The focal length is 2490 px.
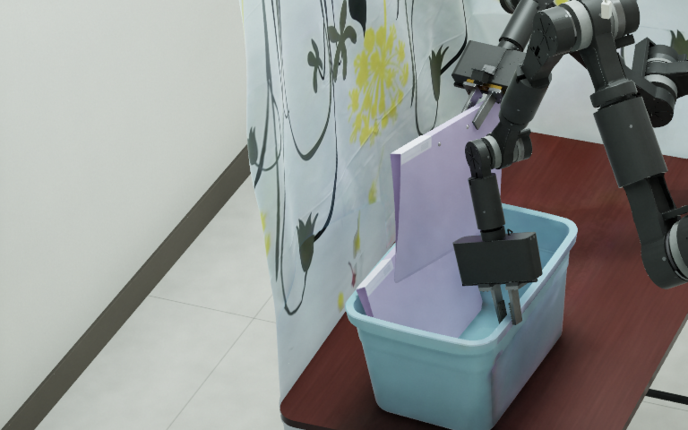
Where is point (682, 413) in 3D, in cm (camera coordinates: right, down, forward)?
(74.5, 43.7, 548.1)

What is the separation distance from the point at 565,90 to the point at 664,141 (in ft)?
0.734

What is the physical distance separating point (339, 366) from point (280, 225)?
0.346 meters

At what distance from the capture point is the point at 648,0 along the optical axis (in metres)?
4.799

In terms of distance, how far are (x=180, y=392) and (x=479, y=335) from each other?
1.315 m

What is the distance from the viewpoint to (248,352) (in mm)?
5800

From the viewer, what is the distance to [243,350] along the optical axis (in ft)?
19.055

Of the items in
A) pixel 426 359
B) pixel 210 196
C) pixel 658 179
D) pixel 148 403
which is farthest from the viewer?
pixel 210 196

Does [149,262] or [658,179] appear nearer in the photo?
[658,179]

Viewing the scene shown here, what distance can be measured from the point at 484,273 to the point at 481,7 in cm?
90.1

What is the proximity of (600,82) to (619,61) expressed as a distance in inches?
1.77

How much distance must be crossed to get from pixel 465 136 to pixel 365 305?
1.116 feet

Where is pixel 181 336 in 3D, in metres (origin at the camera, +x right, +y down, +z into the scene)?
(-0.384, 0.287, 5.875)

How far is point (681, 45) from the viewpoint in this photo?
4828 mm

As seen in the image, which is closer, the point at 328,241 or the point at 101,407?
the point at 328,241

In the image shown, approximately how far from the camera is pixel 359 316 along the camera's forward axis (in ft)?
13.970

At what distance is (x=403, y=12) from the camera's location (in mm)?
4678

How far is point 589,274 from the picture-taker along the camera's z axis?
4684 millimetres

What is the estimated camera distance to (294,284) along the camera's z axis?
14.459ft

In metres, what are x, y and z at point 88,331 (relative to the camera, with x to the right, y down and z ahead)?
(-0.596, 0.270, 5.790)

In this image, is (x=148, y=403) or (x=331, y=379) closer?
(x=331, y=379)

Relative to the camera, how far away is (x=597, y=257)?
4727mm

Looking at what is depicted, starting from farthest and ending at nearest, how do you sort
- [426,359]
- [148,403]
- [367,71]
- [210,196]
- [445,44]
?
[210,196], [148,403], [445,44], [367,71], [426,359]
